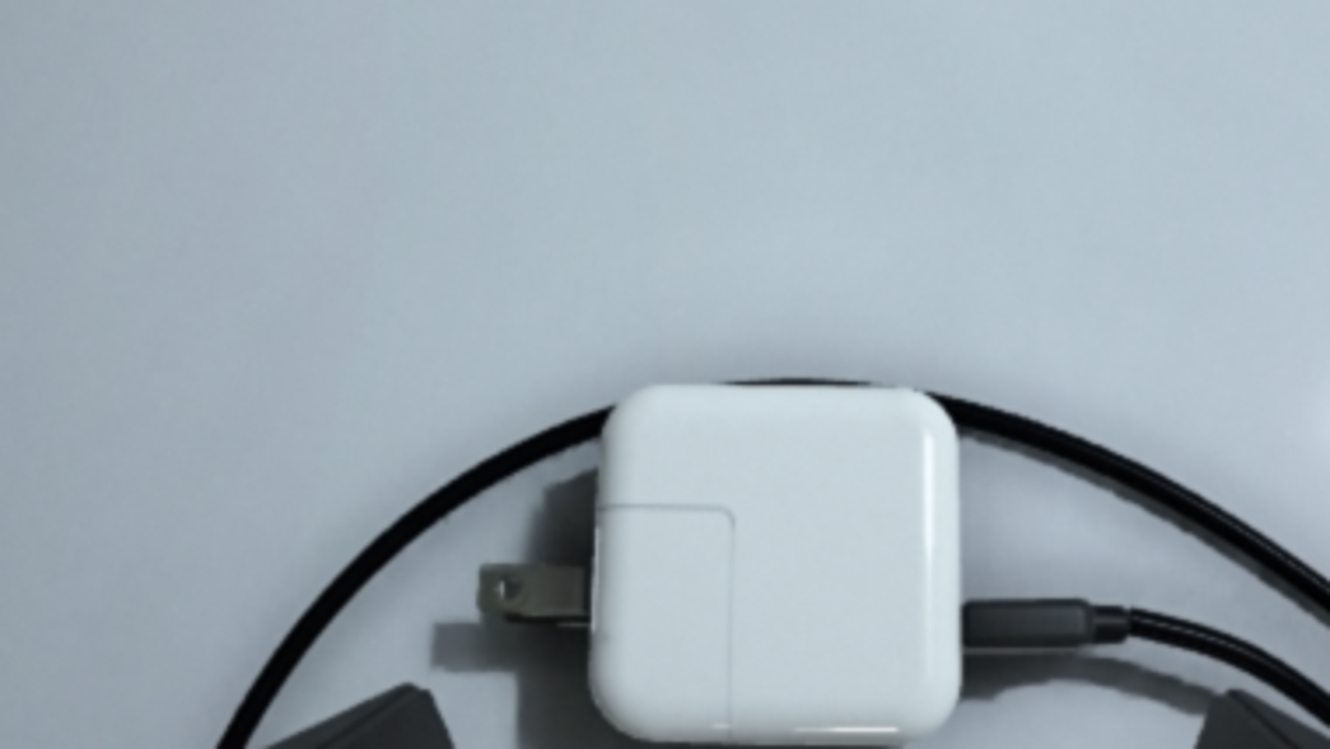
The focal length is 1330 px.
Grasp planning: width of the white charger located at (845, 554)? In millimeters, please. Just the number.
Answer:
61
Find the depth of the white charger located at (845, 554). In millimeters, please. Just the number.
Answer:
158
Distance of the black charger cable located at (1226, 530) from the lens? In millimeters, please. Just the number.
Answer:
184
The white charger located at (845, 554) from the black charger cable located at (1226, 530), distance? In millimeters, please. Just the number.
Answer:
60
